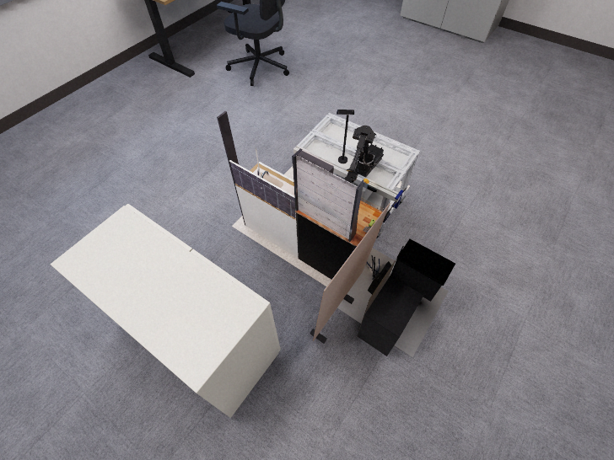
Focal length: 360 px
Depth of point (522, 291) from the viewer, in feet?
7.5
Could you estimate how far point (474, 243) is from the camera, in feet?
8.1
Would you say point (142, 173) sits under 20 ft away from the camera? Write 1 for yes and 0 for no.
1
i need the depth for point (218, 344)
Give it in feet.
4.5
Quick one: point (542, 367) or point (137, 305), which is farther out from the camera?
point (542, 367)
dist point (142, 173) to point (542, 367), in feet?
9.8
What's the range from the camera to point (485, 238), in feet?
8.2
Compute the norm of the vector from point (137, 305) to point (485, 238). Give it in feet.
7.2
